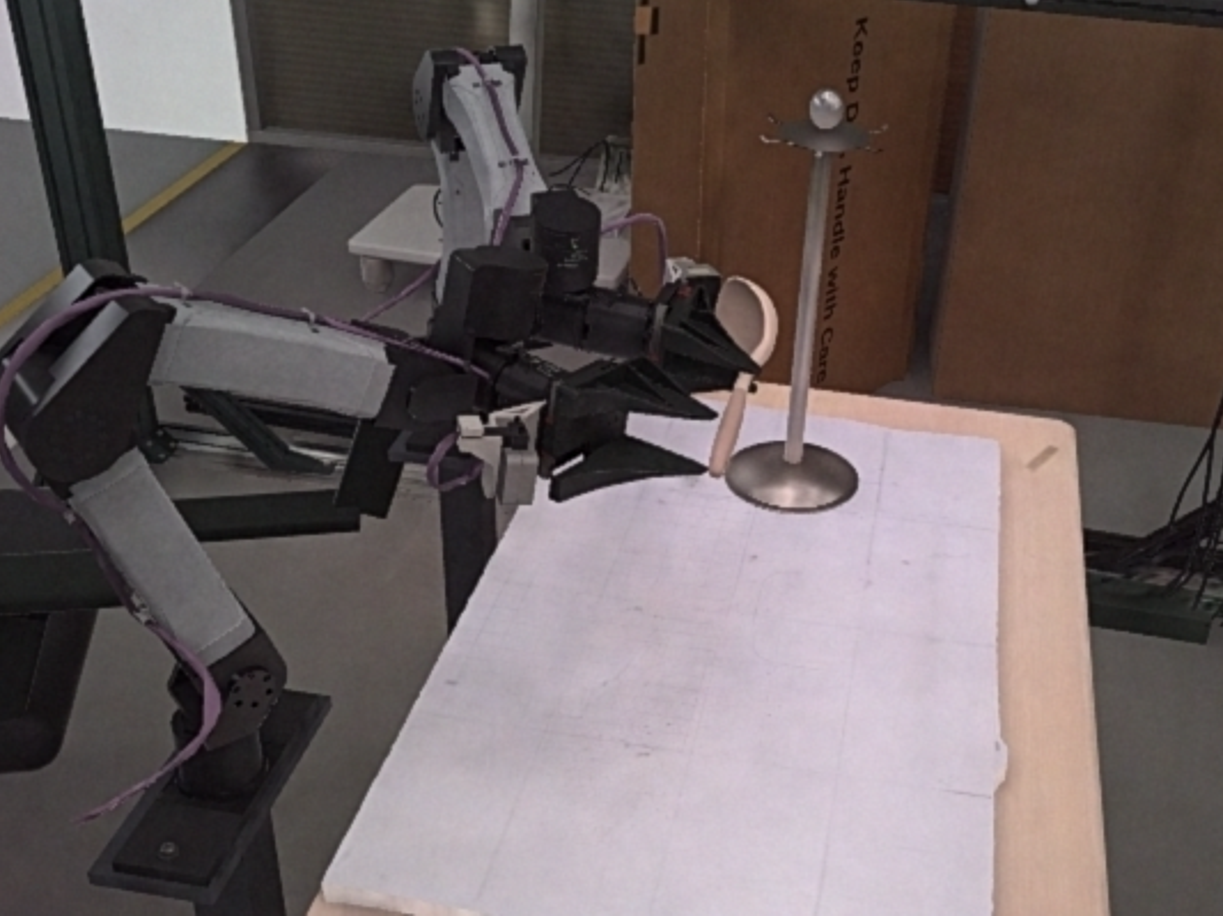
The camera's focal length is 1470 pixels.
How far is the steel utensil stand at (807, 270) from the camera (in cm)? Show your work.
Actual size ≈ 44.4 cm
Opposite edges: (787, 514), (822, 89)
Size in pixels = √((822 − 787)² + (514 − 89)²) = 426 px
Distance from the camera = focal length × actual size ÷ size in pixels = 1470 × 44.4 ÷ 426 = 153.2 cm
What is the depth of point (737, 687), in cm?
130.5
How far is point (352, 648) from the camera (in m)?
2.338
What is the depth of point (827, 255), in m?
2.802
